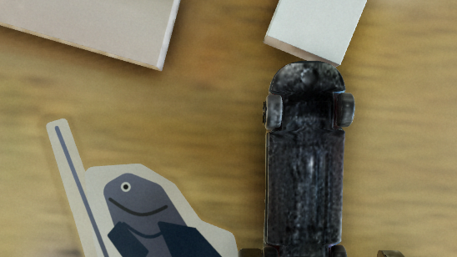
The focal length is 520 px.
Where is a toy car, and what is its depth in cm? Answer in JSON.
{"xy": [308, 132], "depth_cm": 15.5}
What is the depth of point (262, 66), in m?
0.173
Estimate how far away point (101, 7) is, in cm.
15.6
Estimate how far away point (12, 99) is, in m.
0.174
